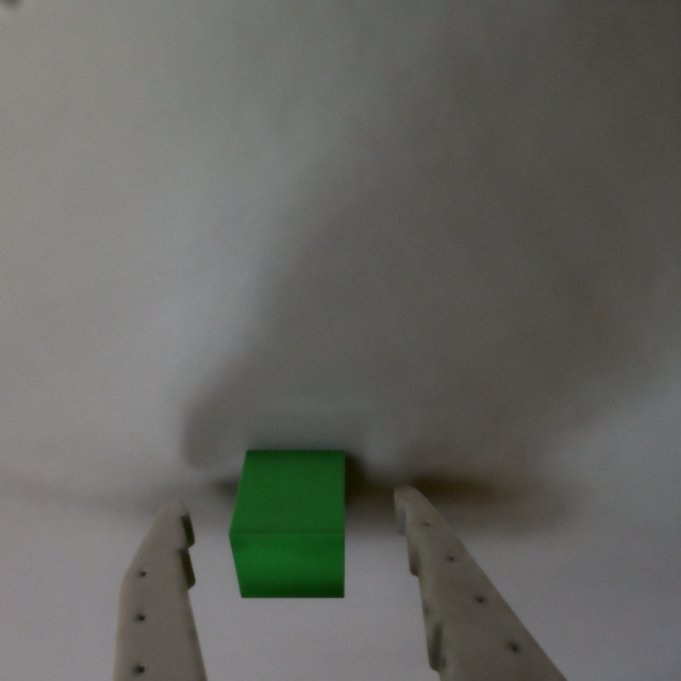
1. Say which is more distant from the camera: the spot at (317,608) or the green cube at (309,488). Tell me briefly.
The spot at (317,608) is the more distant one.
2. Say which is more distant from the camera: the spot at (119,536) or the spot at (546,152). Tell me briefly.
The spot at (119,536) is the more distant one.
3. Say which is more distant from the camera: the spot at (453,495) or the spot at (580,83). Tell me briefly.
The spot at (453,495) is the more distant one.
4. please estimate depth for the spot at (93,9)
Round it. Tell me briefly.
Close to 0.08 m.
